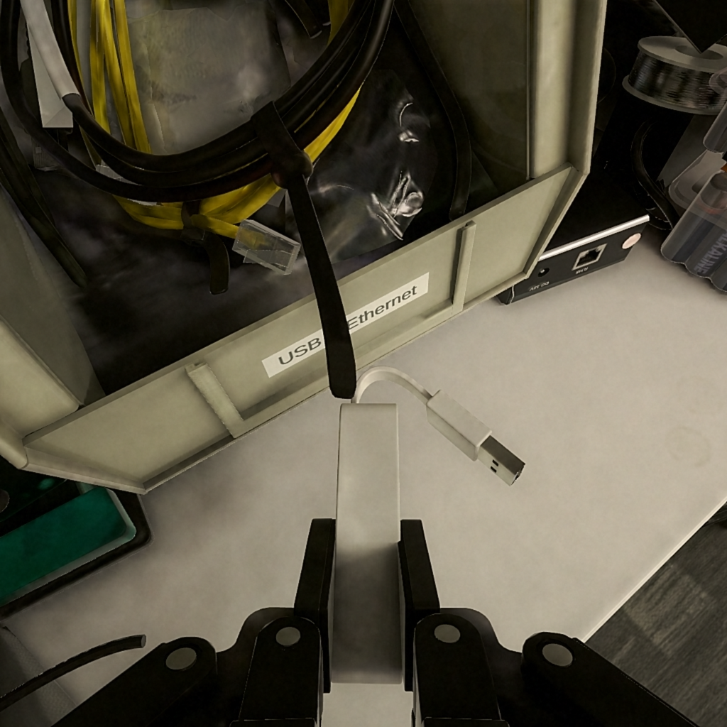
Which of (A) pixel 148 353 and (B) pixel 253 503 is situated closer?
(A) pixel 148 353

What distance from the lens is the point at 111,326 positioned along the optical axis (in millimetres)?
184

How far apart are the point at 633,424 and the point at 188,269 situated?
0.674 ft

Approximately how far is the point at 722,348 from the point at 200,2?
0.920ft

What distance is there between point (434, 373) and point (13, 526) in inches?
7.25

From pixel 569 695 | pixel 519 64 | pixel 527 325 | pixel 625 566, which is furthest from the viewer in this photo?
pixel 527 325

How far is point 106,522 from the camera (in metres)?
0.170

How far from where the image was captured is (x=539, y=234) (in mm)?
207

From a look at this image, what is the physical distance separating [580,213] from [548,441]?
0.375 feet

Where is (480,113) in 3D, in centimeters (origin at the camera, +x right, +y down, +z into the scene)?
(4.4, -9.4, 18.8)

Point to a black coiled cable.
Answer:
(53,77)

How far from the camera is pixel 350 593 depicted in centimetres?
11.8

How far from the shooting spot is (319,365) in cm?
18.7

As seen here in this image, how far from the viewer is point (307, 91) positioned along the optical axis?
0.153 metres

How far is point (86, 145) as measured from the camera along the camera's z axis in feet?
0.669

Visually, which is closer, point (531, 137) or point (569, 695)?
point (569, 695)

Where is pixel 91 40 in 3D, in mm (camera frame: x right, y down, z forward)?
(-111, -132, 204)

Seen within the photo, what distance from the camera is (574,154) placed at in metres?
0.181
